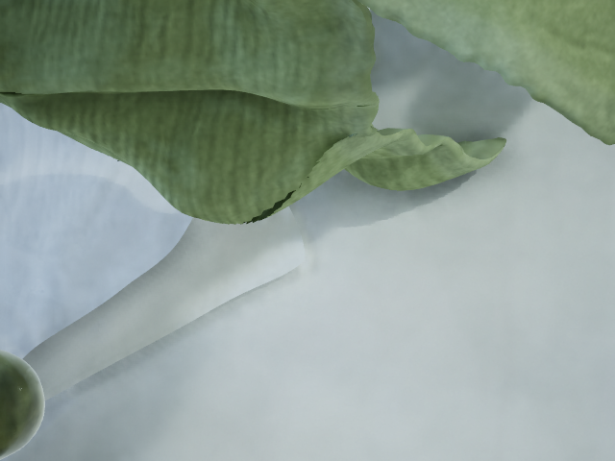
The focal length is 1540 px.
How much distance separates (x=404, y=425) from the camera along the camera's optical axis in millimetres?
422

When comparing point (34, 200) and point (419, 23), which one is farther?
point (34, 200)

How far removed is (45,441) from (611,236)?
18.4 cm

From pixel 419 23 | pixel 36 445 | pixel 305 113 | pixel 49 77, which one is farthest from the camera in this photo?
pixel 36 445

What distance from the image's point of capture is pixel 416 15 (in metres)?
0.222

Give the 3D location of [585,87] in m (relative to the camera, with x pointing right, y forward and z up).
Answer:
(0.041, 0.225, 0.021)

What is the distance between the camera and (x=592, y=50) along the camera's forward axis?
224 millimetres

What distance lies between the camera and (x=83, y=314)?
17.60 inches

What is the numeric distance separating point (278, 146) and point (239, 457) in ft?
0.418

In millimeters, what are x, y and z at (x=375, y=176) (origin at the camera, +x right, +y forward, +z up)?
(18, 407, 14)

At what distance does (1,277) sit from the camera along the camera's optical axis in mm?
458

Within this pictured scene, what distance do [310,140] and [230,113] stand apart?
19mm

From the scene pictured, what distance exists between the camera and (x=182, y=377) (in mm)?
454

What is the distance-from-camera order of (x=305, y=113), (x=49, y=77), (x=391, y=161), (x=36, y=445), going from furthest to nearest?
(x=36, y=445) > (x=391, y=161) > (x=305, y=113) > (x=49, y=77)

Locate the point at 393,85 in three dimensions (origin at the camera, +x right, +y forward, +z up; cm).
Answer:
(2.5, 44.0, 4.1)

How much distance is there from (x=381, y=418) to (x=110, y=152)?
11.3 cm

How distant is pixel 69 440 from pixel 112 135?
150 millimetres

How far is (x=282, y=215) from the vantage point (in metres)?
0.446

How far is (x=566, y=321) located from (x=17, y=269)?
16.2 centimetres

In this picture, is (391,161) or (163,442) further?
(163,442)

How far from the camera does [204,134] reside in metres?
0.346

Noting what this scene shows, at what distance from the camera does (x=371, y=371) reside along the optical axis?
0.429m

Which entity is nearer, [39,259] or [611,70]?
[611,70]
